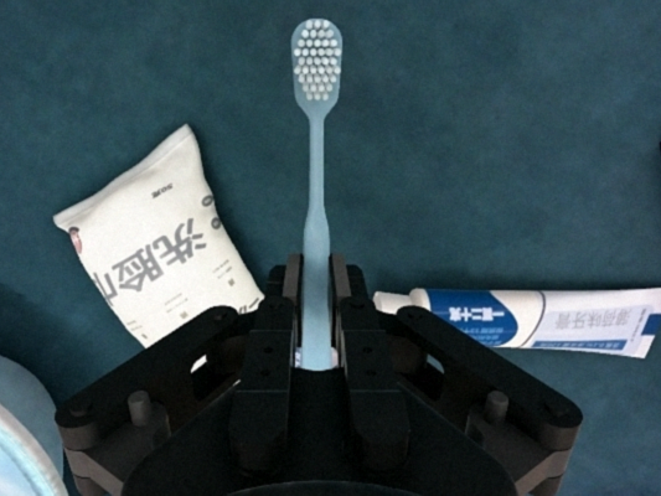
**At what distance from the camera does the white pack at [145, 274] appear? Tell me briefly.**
It's about 27.5 centimeters away.

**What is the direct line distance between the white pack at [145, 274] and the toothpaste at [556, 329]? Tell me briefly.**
26.4 centimeters

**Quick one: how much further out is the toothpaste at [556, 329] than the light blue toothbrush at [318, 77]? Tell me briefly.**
Approximately 15.4 centimeters.

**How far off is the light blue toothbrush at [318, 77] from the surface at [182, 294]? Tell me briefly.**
They're about 17.5 centimeters apart.

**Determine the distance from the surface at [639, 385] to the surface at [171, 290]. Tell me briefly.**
About 34.2 centimeters, straight-line.

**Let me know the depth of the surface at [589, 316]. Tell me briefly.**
That's 30.8 centimeters.

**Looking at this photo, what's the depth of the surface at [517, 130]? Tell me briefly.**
Somewhere near 28.8 centimeters.

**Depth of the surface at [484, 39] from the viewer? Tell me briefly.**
I'd say 27.1 centimeters.

